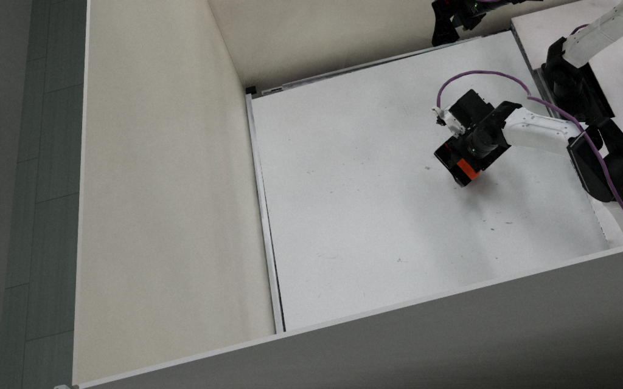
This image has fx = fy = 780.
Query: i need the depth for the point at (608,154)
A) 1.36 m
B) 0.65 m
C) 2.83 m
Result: A
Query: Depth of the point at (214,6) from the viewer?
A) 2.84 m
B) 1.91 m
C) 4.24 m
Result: B
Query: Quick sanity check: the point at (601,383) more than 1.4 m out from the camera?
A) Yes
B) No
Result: B
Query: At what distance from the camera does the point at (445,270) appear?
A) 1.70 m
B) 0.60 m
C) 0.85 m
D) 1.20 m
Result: A
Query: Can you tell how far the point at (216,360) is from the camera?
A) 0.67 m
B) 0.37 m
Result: A
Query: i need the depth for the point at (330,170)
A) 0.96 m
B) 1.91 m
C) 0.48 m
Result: B
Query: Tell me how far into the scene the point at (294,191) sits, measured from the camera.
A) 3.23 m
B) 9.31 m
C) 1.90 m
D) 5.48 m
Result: C
